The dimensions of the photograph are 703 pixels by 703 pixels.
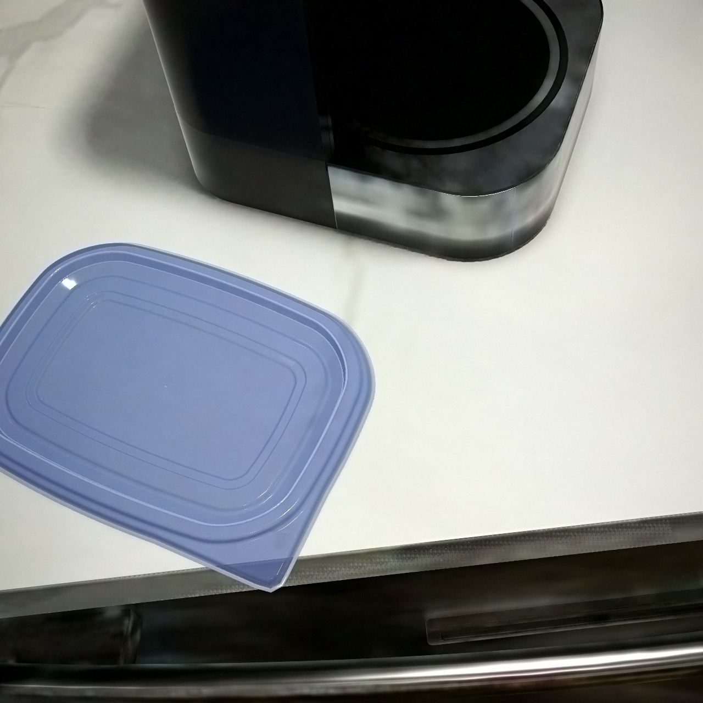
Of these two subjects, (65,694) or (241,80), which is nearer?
(241,80)

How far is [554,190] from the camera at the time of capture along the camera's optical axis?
1.496ft

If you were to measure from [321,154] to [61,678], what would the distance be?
0.26m

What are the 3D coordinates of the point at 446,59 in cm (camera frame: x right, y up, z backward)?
(4.1, 12.4, -46.2)

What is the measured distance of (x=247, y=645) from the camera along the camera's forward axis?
561 millimetres

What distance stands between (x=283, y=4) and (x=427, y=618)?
315 millimetres

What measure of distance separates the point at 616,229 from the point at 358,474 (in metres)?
0.16

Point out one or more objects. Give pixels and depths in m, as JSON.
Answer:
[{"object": "pale blue lid", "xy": [239, 401], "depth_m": 0.434}]

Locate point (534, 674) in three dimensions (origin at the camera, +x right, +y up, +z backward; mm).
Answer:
(78, -138, -464)

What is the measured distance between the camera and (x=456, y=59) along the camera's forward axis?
46.1 cm

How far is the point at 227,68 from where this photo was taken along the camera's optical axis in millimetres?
410

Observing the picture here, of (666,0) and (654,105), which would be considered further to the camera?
(666,0)

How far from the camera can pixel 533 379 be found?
1.414ft

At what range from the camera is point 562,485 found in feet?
1.34

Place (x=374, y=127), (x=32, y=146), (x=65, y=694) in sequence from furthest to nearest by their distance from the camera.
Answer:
(x=32, y=146)
(x=65, y=694)
(x=374, y=127)

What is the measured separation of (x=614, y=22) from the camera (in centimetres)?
52.5

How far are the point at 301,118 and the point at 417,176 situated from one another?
0.05m

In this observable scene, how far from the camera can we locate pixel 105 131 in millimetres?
517
